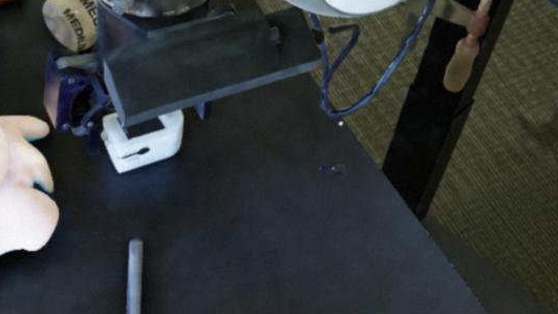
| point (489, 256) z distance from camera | 1.6 metres. |
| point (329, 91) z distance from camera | 1.8 metres. |
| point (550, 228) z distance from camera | 1.7 metres. |
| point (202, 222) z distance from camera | 0.7 metres. |
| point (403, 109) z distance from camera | 1.3 metres. |
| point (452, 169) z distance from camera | 1.7 metres. |
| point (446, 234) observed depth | 1.5 metres. |
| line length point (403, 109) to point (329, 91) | 0.5 metres. |
